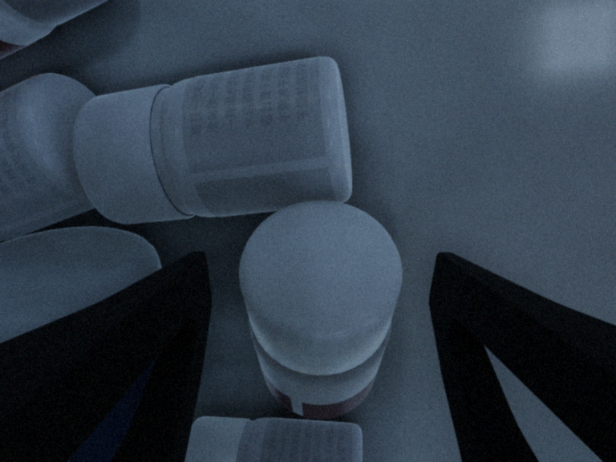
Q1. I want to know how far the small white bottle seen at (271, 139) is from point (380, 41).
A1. I'd say 4.0 cm.

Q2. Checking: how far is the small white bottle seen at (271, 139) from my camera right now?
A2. 8.2 cm.

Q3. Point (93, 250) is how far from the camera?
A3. Approximately 11.4 cm.

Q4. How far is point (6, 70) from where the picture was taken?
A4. Looks like 11.2 cm.

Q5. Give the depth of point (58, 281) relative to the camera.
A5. It's about 10.1 cm away.

